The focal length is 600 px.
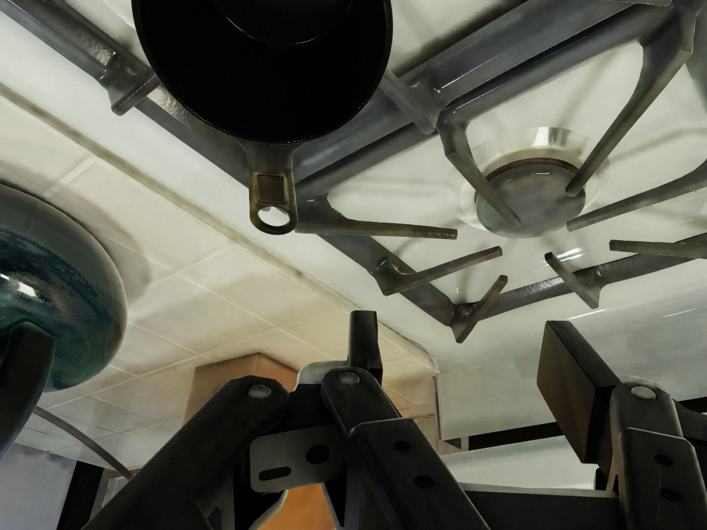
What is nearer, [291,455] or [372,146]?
[291,455]

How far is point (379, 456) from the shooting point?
96 millimetres

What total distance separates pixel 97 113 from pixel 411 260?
0.24m

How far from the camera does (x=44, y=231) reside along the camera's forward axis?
36.7 centimetres

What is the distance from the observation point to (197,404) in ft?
1.91

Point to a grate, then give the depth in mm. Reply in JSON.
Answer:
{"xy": [666, 33], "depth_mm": 264}

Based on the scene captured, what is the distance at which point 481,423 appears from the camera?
21.04 inches

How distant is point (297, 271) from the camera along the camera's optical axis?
1.515 ft

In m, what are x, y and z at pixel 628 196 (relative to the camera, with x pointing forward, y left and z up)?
(0.403, -0.185, 0.046)

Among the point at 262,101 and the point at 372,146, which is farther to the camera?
the point at 372,146

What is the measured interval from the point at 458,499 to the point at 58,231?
0.36m

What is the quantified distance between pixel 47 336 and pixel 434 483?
0.34 m

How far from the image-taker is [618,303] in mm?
485

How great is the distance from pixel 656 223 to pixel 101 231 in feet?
1.27

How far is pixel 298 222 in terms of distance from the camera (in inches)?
14.90

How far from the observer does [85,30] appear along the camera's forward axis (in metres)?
0.29

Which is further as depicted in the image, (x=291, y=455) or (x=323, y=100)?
(x=323, y=100)

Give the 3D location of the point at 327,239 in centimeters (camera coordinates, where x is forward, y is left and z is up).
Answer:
(42.5, 1.8, 1.8)
